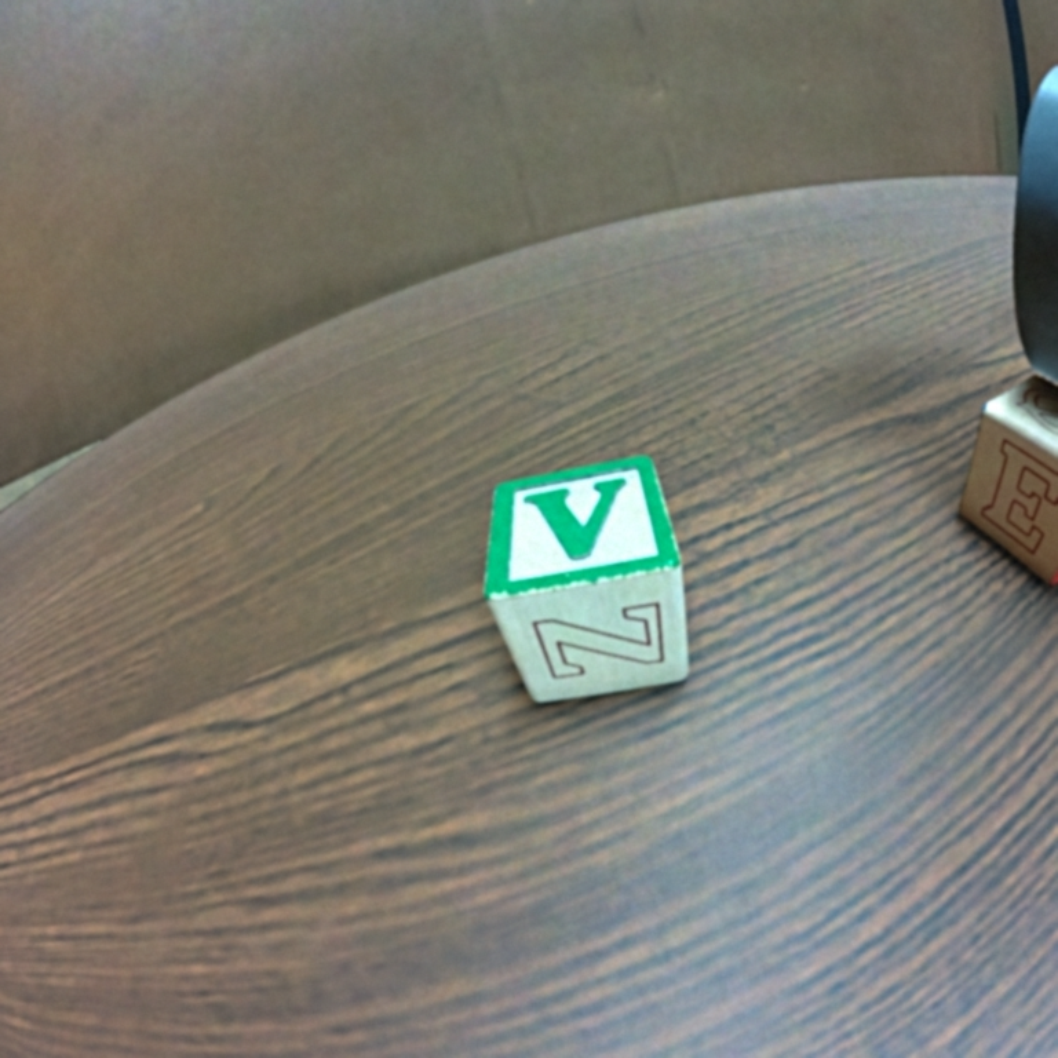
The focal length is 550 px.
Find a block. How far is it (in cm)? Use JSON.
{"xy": [566, 548], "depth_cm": 8.3}
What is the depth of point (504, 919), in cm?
6.9
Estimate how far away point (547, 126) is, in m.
0.376
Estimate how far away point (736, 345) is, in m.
0.192
